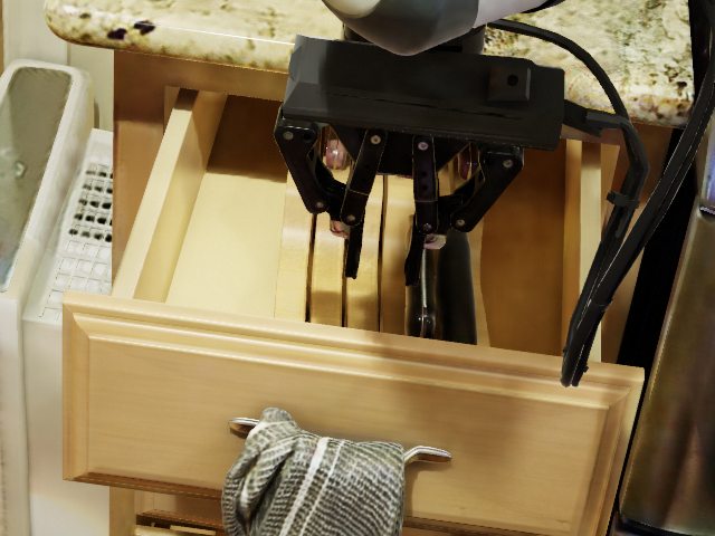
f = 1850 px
What depth would a depth sensor at the camera report for pixel (140, 352) in millimeters?
1033 mm

Please report the distance between the lens and pixel (391, 496). [millimeters]
1031 mm

Does the camera see pixel (334, 496) at a greater distance than pixel (80, 243)? (Y/N)
N

Estimate, in the real 3D scene, the distance from pixel (437, 379) to pixel (334, 496). [millimeters]
87 mm

